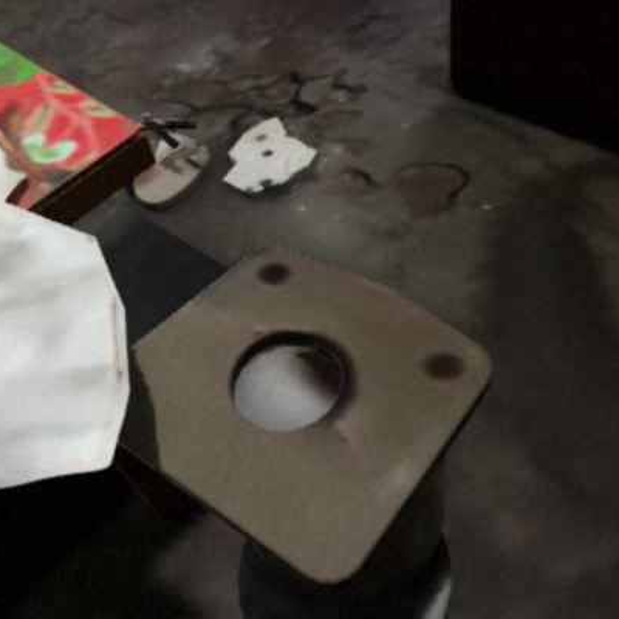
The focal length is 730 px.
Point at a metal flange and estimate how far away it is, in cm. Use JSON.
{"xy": [263, 491], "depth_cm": 24.2}
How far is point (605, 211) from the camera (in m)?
0.73
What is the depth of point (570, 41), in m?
0.72
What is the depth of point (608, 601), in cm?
51.2
